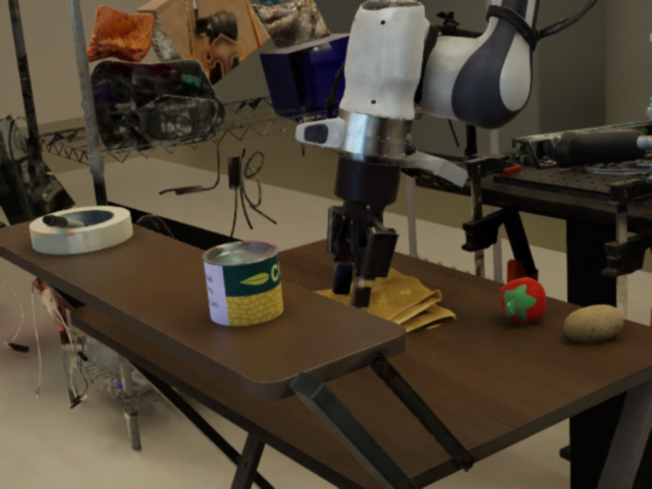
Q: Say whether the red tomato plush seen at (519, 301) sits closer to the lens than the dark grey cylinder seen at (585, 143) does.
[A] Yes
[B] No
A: [A]
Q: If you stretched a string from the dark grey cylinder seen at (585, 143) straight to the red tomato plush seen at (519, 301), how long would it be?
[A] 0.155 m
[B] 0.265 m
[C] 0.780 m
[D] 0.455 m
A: [D]
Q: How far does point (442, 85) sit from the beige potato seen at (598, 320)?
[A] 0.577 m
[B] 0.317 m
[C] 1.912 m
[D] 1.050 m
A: [B]
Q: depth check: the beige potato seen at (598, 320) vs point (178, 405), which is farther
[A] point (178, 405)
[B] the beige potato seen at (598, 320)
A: [A]
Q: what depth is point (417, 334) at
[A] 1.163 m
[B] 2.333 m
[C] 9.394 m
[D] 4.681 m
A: [A]
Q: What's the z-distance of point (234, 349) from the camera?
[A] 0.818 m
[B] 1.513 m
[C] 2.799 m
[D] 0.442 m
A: [A]
